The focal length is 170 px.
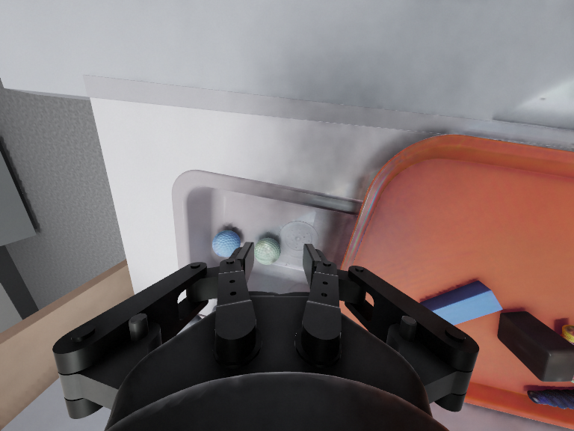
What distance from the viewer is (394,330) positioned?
71mm

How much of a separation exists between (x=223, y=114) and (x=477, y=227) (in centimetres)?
26.2

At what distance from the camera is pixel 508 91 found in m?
0.134

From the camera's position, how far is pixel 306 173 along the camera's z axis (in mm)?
172

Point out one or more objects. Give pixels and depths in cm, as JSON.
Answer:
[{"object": "dark blue rope", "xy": [551, 399], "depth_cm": 21.1}, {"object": "blue ball", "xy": [220, 242], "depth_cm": 24.6}, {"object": "black box", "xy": [554, 355], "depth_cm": 15.1}, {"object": "green ball", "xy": [267, 256], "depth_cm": 24.1}]

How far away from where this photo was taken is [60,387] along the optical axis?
0.189 metres

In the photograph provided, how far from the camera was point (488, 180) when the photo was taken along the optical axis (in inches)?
5.83

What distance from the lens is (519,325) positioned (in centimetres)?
17.4

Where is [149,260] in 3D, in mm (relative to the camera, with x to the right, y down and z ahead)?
(-193, 64, 243)

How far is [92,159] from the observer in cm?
102.8

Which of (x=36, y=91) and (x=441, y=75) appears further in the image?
(x=36, y=91)

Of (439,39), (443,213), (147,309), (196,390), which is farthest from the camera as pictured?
(443,213)

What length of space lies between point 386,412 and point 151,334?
0.078 meters

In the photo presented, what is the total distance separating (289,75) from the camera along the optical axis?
149mm

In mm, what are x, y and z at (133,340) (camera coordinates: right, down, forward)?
(-54, 44, 61)

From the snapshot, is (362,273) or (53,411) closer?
(362,273)

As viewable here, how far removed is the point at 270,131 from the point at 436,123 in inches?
5.54

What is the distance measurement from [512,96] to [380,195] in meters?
0.118
